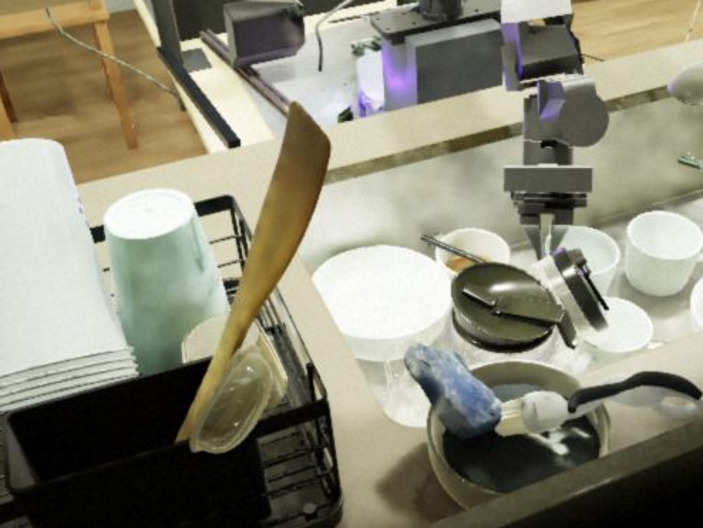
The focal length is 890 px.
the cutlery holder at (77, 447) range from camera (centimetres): 60
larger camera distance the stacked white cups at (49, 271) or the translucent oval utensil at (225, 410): stacked white cups
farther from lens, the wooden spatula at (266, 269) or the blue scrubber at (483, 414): blue scrubber
